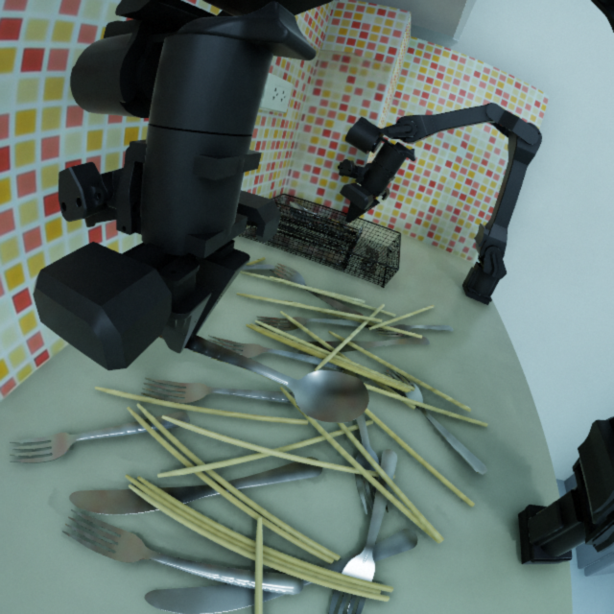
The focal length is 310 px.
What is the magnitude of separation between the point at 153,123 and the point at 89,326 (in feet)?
0.318

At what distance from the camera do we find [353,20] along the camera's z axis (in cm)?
50.9

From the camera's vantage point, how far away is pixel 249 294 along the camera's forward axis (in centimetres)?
44.0

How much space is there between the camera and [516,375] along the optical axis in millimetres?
427

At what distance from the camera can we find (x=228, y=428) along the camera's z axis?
25.5cm

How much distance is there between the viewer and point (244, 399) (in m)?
0.286

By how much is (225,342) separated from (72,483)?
22.1 cm

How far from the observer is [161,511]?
0.175 m

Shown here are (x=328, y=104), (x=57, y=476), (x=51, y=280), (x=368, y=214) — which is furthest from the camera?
(x=368, y=214)

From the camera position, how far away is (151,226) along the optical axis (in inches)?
5.69

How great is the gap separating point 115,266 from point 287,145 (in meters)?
0.666

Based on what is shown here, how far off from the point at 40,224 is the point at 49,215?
12mm

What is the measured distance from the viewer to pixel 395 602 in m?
0.148

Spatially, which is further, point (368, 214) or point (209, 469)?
point (368, 214)

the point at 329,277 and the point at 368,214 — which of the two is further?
the point at 368,214

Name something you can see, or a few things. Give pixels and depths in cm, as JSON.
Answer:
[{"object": "silver fork", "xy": [243, 578], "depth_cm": 14.6}, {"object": "bamboo chopstick", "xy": [349, 578], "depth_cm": 15.8}, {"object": "silver knife", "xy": [106, 497], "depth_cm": 16.6}]

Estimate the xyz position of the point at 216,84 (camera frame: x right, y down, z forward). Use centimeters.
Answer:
(-3.9, -9.6, 10.6)

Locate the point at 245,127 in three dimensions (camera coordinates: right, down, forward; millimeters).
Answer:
(-30, -87, 131)
